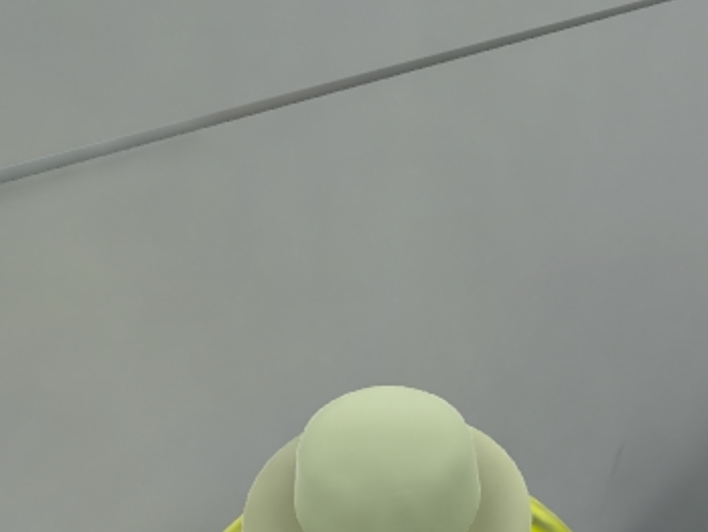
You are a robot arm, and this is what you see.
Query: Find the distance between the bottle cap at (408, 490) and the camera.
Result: 5.7 centimetres.
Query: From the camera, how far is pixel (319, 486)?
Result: 5.9 centimetres.
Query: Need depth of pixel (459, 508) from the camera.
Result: 6.0 centimetres.
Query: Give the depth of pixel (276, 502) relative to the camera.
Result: 6.8 centimetres.
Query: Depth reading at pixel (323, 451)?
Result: 6.2 centimetres.
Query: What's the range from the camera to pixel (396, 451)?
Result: 6.1 centimetres.
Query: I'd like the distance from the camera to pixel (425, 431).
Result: 6.3 centimetres.
